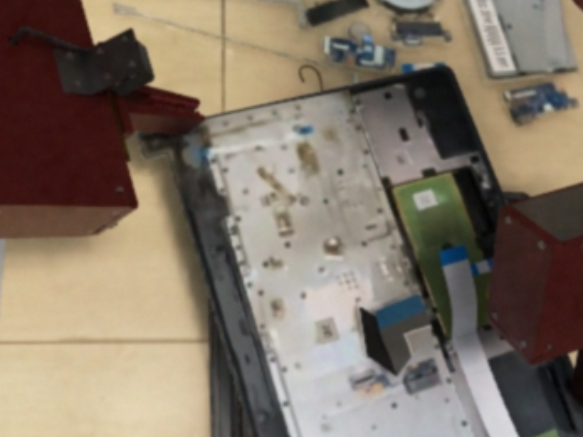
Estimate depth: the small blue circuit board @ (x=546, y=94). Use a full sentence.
The distance between the lens and the small blue circuit board @ (x=546, y=94) is 0.589 meters.
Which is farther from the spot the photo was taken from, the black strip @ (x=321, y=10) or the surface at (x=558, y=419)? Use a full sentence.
Of the black strip @ (x=321, y=10) and the surface at (x=558, y=419), the one farther from the camera is the black strip @ (x=321, y=10).
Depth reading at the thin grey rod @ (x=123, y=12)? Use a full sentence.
Measured from the camera, the thin grey rod @ (x=123, y=12) is 0.544 meters away.
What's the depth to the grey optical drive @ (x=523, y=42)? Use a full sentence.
The scene depth at the grey optical drive @ (x=523, y=42) is 0.595 meters.
